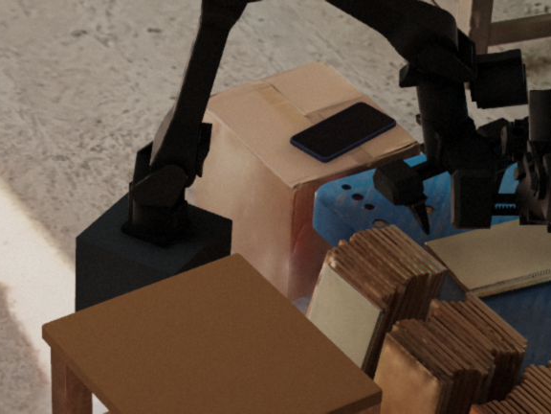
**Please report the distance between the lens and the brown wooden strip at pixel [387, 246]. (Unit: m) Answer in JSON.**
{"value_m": 3.35}

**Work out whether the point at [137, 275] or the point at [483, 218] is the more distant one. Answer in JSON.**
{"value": "point at [137, 275]"}

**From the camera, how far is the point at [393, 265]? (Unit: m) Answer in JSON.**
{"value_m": 3.32}

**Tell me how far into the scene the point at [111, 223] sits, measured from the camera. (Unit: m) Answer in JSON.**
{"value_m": 3.46}

